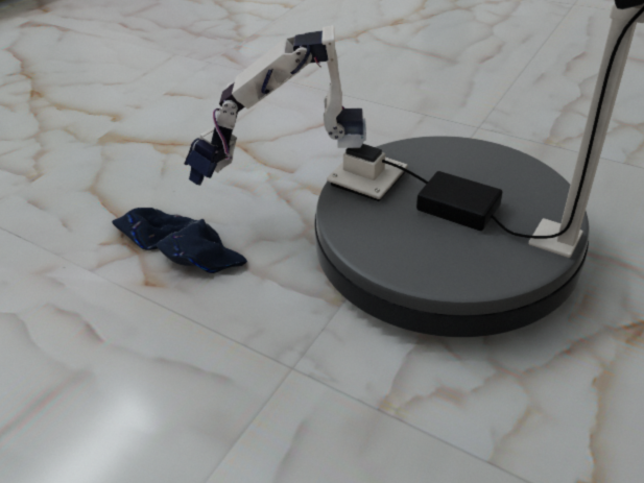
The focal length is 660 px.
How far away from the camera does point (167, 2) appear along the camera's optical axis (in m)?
1.68

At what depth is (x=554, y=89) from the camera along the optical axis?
4.096ft

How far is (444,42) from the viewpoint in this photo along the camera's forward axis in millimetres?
1423

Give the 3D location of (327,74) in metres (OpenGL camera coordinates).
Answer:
(0.010, 0.341, -1.338)

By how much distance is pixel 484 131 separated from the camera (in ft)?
3.77

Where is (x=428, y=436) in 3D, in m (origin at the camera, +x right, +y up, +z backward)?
(0.113, -0.207, -0.709)

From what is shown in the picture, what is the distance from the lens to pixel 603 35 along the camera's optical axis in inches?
55.37

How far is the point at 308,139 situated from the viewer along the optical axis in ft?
3.80

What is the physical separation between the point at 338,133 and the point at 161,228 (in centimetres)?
31.1

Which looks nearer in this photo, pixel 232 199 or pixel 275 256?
pixel 275 256

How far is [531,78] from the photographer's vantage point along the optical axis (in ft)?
4.21

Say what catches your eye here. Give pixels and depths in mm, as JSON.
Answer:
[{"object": "dark navy cloth", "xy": [196, 244], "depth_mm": 899}]

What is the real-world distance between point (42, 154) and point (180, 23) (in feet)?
1.91

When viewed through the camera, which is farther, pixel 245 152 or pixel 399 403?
pixel 245 152

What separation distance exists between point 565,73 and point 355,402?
863 mm

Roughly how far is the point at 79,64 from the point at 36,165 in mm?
398

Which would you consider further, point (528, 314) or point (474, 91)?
point (474, 91)

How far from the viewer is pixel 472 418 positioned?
724 millimetres
